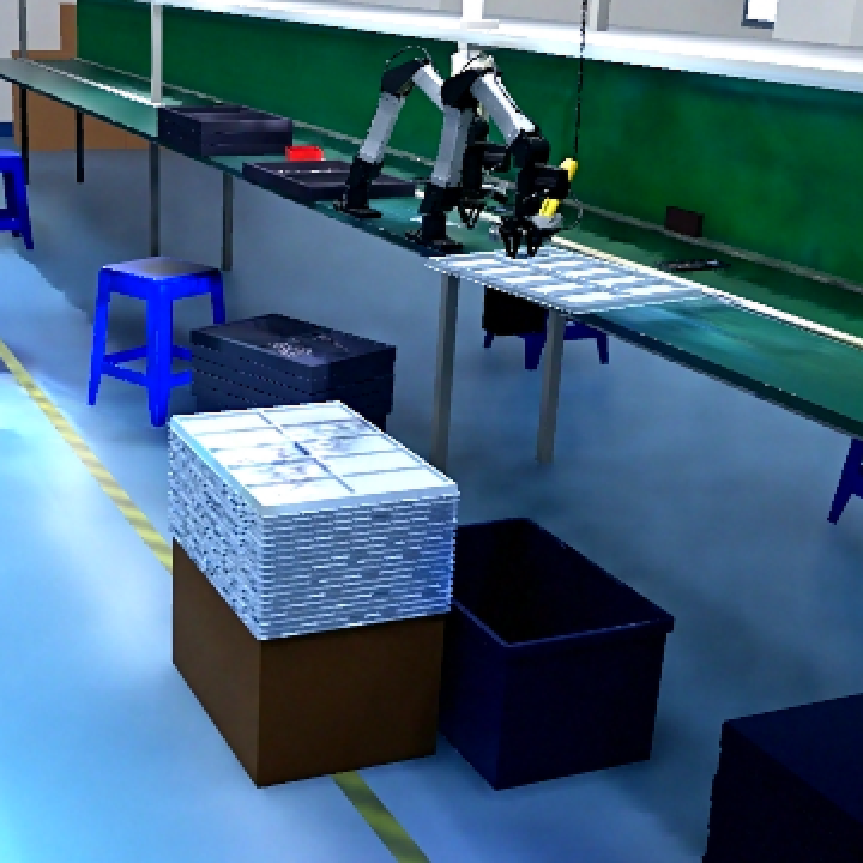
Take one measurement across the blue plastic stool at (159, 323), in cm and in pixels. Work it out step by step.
Actual span ≈ 57.3 cm
Edges: (151, 415), (165, 256)
Span in pixels = √((165 - 151)² + (415 - 256)²) = 160 px
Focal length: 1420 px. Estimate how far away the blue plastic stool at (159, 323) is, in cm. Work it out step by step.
Depth = focal length · actual span / span in pixels = 1420 · 57.3 / 160 = 508.5 cm
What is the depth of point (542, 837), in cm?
255.7
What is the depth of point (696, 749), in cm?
286.4
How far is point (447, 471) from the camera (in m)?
4.40
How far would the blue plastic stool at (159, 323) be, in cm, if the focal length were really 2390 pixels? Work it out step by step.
Depth = focal length · actual span / span in pixels = 2390 · 57.3 / 160 = 855.9 cm
